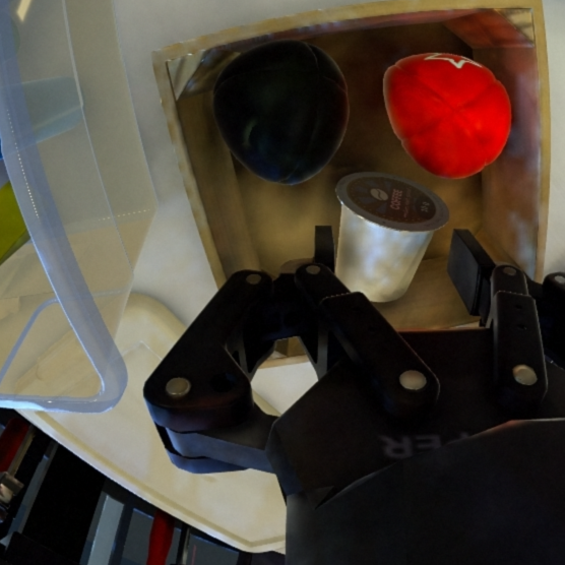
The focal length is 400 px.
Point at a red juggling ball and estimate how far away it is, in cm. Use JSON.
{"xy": [433, 102], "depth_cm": 12.5}
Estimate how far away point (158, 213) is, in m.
0.196
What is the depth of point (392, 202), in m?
0.165
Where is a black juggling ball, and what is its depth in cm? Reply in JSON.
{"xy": [285, 111], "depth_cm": 12.4}
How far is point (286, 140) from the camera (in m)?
0.129
